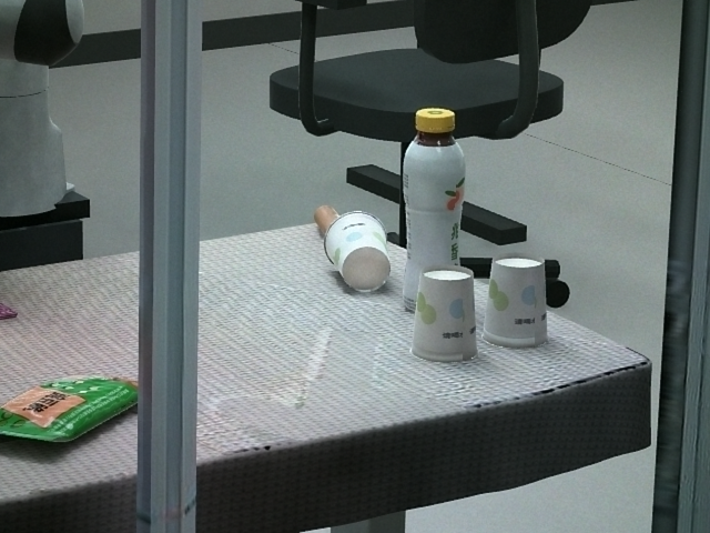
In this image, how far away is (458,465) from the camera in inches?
104.67

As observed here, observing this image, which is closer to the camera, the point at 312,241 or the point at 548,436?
the point at 548,436

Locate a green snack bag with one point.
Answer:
(68,418)

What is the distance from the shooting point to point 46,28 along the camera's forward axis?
2800mm

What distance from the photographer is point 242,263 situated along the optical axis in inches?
122.35

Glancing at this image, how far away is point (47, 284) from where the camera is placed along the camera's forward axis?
301.7 cm

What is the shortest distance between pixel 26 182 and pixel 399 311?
0.54 metres

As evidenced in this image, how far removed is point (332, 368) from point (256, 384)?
3.62 inches

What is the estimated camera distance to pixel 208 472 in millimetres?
2509

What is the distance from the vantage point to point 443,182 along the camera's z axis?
2888mm

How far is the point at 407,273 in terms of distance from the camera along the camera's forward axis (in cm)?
293.7

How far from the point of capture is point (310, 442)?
100.83 inches

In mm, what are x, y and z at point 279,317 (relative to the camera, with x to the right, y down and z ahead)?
(-81, 54, 2920)

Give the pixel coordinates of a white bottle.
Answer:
[429,167]

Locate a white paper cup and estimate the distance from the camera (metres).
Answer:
(352,240), 3.010 metres

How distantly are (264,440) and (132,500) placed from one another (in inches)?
5.94

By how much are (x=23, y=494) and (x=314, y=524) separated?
30.7cm

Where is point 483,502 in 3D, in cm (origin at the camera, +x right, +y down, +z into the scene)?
(20.4, 37.5, 438.0)

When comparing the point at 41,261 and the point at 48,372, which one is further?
the point at 41,261

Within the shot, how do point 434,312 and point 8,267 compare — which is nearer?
point 434,312
